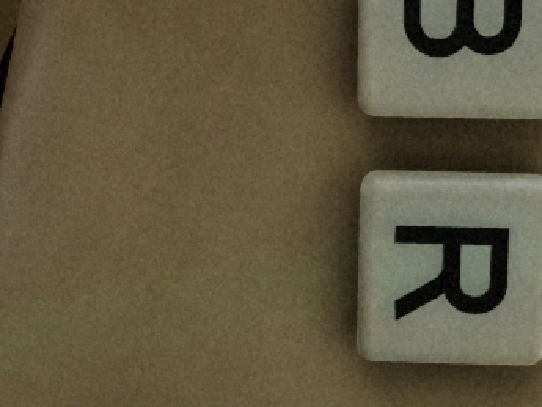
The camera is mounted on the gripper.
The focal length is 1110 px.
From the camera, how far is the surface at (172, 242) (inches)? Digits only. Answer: 4.5
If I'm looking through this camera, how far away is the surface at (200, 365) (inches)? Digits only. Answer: 4.6
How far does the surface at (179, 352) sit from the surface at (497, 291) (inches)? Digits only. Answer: 1.3
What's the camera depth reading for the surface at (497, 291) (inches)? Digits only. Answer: 4.2
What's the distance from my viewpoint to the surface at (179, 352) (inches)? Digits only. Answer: 4.6
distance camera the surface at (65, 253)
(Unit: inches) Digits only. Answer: 4.6
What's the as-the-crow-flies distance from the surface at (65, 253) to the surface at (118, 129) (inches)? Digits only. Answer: 0.6
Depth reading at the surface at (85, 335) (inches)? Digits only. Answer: 4.6
